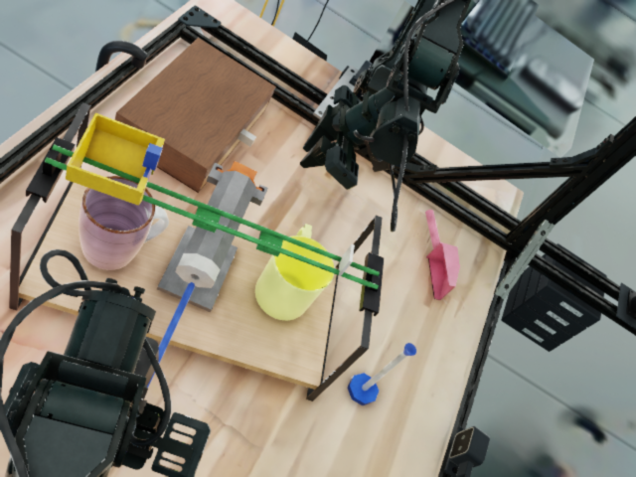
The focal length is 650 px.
Roughly how much farther back than the blue disc-ended rod at (365,392) is the scoop at (445,279)? Measure in inches. Number only.
7.1
Taking the yellow container at (121,159) as the closer one, how much farther is point (350,330)? Measure in inches. Number only.
9.8
How much distance separates the camera from point (328,224)? Measure in inches. Number only.
42.3
